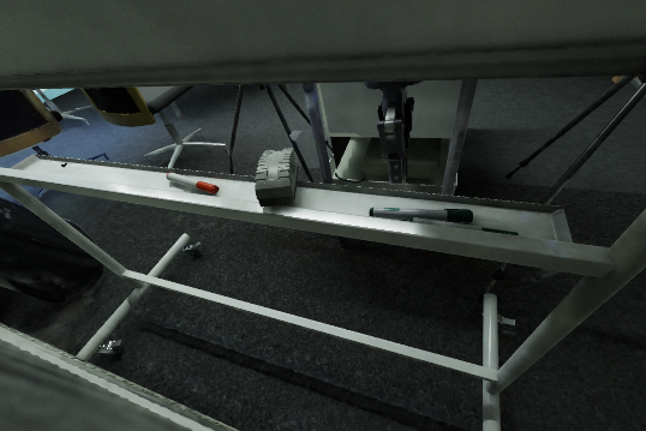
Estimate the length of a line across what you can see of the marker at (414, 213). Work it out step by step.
Physical size ≈ 11.1 cm
Opposite edges: (368, 212), (447, 215)
Size in pixels = √((447 - 368)² + (215 - 212)²) = 79 px
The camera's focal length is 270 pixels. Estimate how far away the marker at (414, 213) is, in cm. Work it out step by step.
Distance = focal length × physical size / size in pixels = 270 × 11.1 / 79 = 37.9 cm
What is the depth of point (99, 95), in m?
1.511
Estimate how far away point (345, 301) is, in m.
1.035
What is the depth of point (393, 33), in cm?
21.8
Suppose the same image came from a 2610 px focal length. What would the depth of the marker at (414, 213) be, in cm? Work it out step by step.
Distance = focal length × physical size / size in pixels = 2610 × 11.1 / 79 = 366.7 cm
